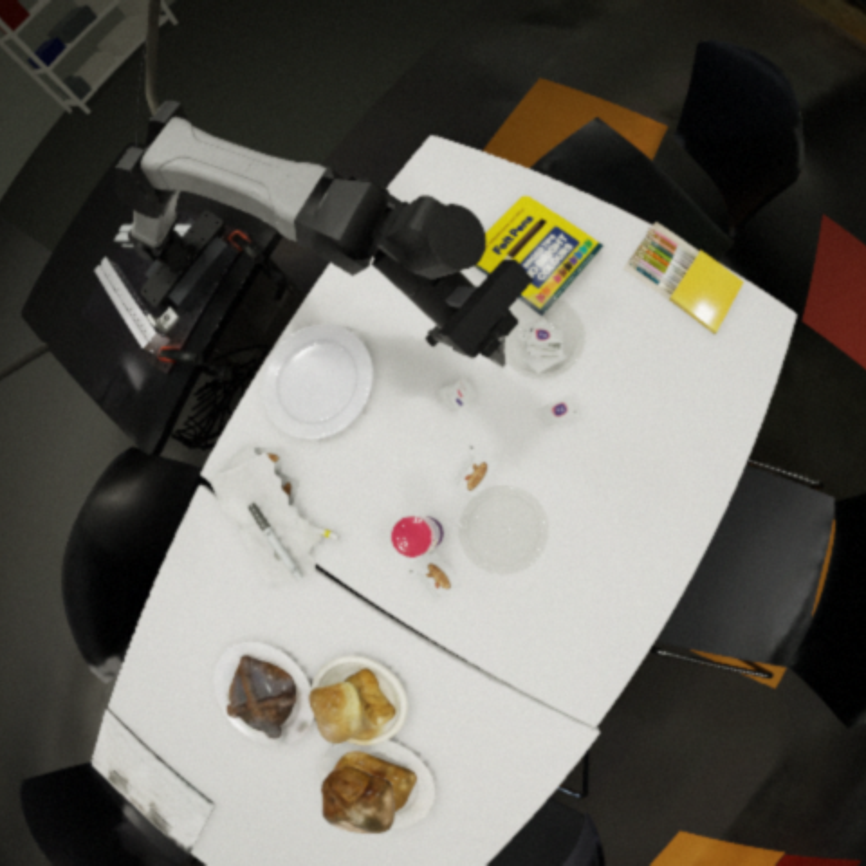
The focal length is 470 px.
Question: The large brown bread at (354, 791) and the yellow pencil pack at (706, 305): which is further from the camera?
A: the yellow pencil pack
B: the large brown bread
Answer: A

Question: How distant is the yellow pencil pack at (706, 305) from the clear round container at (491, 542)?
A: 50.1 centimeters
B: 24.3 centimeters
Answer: A

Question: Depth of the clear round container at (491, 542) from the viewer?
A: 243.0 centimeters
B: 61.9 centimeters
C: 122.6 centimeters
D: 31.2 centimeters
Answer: B

